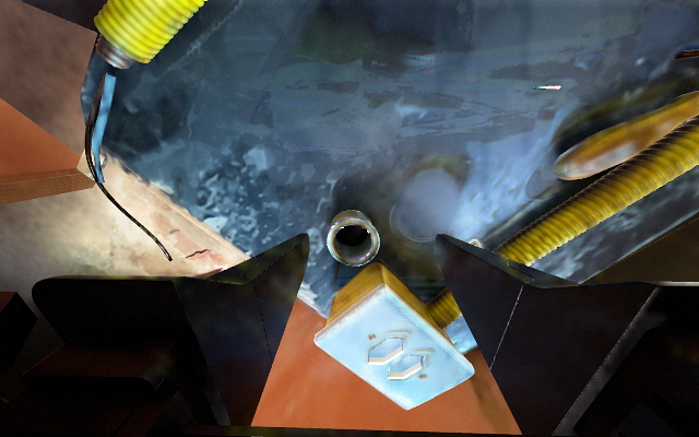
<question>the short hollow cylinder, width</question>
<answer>4.6 cm</answer>
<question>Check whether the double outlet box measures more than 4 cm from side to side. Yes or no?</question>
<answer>Yes</answer>
